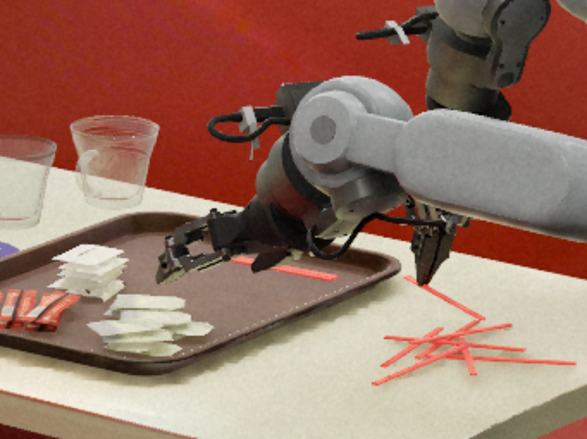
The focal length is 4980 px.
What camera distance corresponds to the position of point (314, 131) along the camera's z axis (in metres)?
3.782

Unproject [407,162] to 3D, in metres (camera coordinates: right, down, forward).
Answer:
(0.085, -0.043, 3.737)

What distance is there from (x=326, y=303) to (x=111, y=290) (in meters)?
0.203

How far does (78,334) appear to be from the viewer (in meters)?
4.349

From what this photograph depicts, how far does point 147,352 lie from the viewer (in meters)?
4.291

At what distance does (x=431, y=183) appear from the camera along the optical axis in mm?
3724

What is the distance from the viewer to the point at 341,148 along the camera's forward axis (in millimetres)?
3771

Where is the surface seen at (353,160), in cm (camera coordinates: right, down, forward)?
(4.6, -4.4, 376.8)

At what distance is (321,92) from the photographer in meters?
3.807

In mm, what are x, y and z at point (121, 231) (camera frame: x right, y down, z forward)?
(-161, 11, 4643)

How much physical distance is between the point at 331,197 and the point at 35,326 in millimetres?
620

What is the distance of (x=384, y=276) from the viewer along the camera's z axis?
14.721ft

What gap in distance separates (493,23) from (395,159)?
423mm

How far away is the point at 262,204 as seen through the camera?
3893mm

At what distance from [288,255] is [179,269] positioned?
110mm

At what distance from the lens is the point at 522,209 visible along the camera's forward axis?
3.681 m

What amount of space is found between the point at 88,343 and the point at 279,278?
273 millimetres

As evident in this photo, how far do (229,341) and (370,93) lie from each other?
1.795 ft
